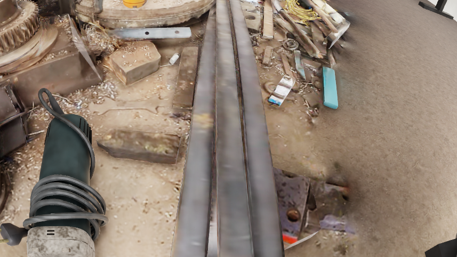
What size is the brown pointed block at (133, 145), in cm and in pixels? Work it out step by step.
Actual size: about 12.0 cm
Opposite edges: (96, 142), (178, 150)
Size in the image = sqrt((178 - 96)^2 + (150 - 142)^2) = 82 px
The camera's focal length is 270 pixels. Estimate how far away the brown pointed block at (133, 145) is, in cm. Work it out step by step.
Distance from the camera = focal length * actual size / size in the image = 270 * 12.0 / 82 = 39.5 cm
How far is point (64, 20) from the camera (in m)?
0.500
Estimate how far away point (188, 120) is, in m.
0.446
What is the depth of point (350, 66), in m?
0.650
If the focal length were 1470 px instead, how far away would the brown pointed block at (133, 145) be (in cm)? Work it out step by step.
Distance from the camera = focal length * actual size / size in the image = 1470 * 12.0 / 82 = 215.1 cm
